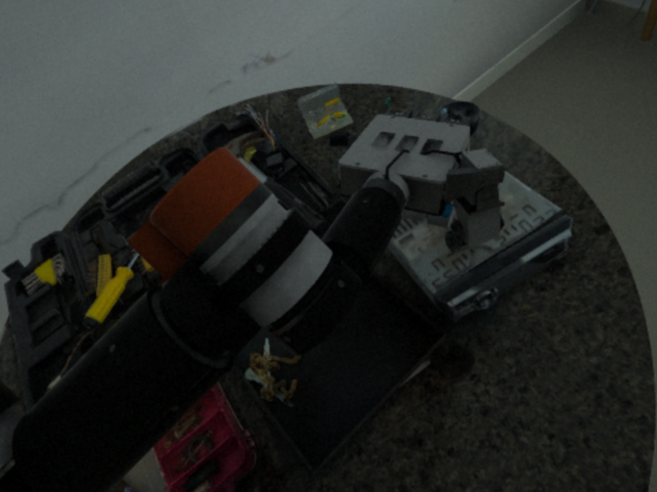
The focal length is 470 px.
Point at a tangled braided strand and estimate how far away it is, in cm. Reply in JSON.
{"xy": [261, 366], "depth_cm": 63.1}
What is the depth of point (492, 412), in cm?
52.9
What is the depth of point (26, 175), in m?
1.018
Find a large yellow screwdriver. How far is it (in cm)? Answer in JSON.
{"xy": [121, 276], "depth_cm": 73.8}
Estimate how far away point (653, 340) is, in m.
1.168
